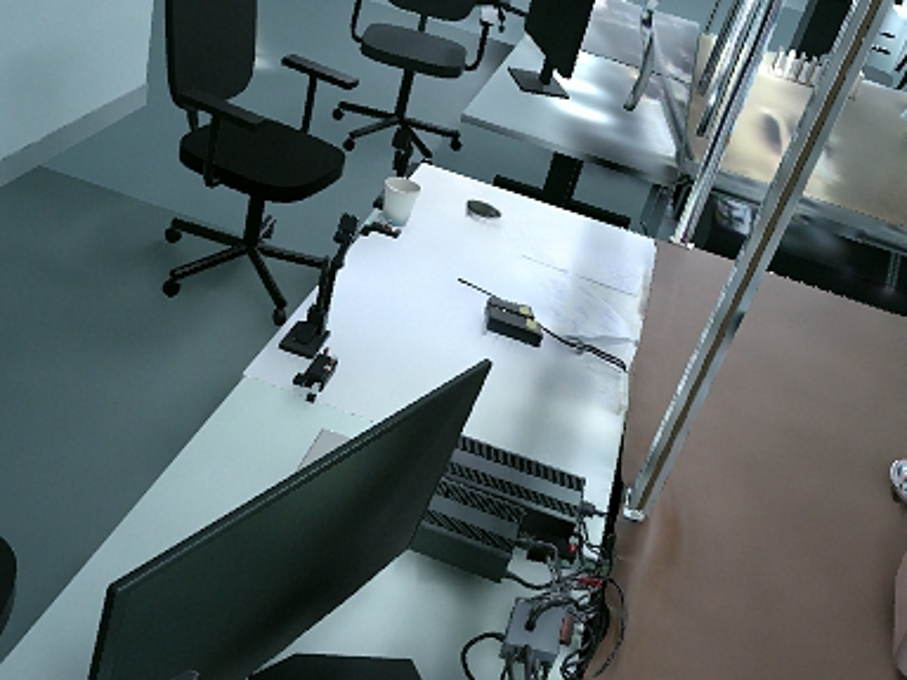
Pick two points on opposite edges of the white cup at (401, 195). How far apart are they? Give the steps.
Actual size ≈ 12.5 cm
Opposite edges: (399, 226), (403, 177)
Size in pixels = sqrt((403 - 399)^2 + (226 - 177)^2) = 49 px
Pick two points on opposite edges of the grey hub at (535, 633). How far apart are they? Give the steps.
Actual size ≈ 9.4 cm
Opposite edges: (505, 628), (571, 640)
Size in pixels = sqrt((571 - 505)^2 + (640 - 628)^2) = 67 px
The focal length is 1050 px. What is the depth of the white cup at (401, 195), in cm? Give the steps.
Depth = focal length * actual size / size in pixels = 1050 * 12.5 / 49 = 267.9 cm
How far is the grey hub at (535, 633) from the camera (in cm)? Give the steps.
Depth = focal length * actual size / size in pixels = 1050 * 9.4 / 67 = 147.3 cm
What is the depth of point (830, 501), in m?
1.960
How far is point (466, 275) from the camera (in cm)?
241.9
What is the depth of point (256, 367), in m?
1.922
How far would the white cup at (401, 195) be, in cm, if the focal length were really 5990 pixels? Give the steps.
Depth = focal length * actual size / size in pixels = 5990 * 12.5 / 49 = 1528.1 cm
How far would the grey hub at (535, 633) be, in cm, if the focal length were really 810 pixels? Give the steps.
Depth = focal length * actual size / size in pixels = 810 * 9.4 / 67 = 113.6 cm
